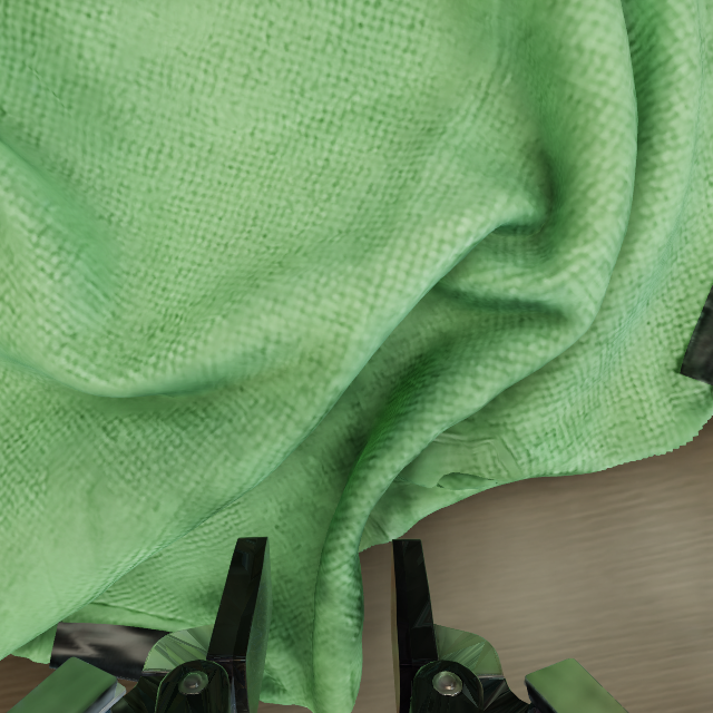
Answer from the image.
- How far is the spot at (x=61, y=195) located from the spot at (x=535, y=631)? [millimeters] Tell me briefly.
- Roughly 169 mm.
- Between the spot at (x=132, y=130) and the spot at (x=707, y=660), which is at greater depth? Tell me briefly.
- The farther one is the spot at (x=707, y=660).
- Checking: how far is the spot at (x=61, y=195) from my camera right now? [millimeters] Tell me briefly.
- Close to 139 mm.
- Is the spot at (x=319, y=485) nearer the camera than the spot at (x=333, y=351), or is it the reverse? Tell me briefly.
- I'd say the spot at (x=333, y=351).
- Tell me the distance from the viewpoint to the spot at (x=293, y=543). [millimeters] Tell me briefly.
- I'd estimate 182 mm.
